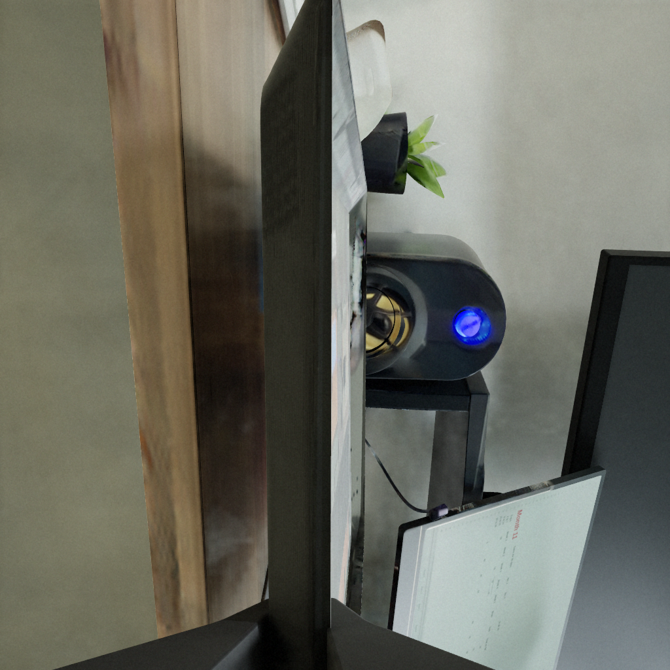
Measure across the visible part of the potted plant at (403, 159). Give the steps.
Real span ≈ 7.2 cm
Endpoints: (402, 194), (406, 120)
Apparent span = sqrt((406 - 402)^2 + (194 - 120)^2) = 74 px
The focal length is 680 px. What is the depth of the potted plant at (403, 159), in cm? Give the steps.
Depth = focal length * real span / apparent span = 680 * 7.2 / 74 = 66.2 cm
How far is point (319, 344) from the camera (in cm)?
10.1
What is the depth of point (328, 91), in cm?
9.7
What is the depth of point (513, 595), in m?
0.727
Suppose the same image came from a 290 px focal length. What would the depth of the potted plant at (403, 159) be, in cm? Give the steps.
Depth = focal length * real span / apparent span = 290 * 7.2 / 74 = 28.2 cm
